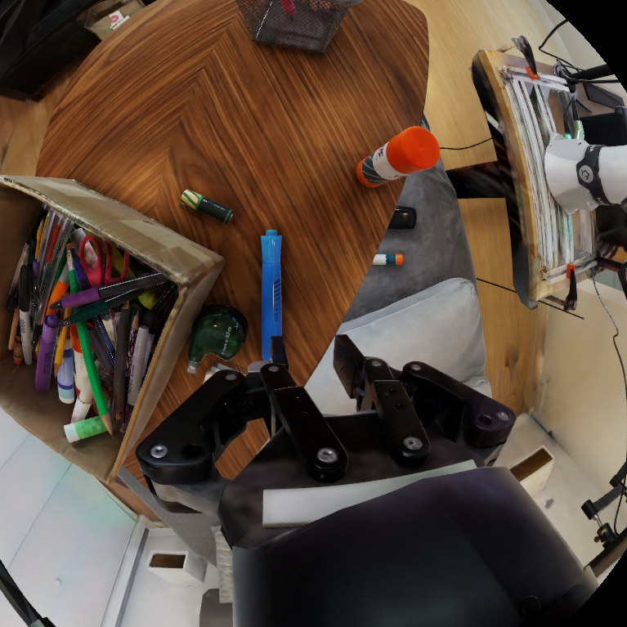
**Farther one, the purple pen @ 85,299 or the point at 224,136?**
The point at 224,136

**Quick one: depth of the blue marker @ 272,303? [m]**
Around 0.249 metres

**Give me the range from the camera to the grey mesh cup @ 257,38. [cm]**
Around 17.6 centimetres

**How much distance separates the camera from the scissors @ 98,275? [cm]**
Around 18.8 centimetres

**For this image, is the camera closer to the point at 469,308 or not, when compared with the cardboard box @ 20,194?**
No

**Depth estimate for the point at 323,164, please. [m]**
Around 0.234 metres

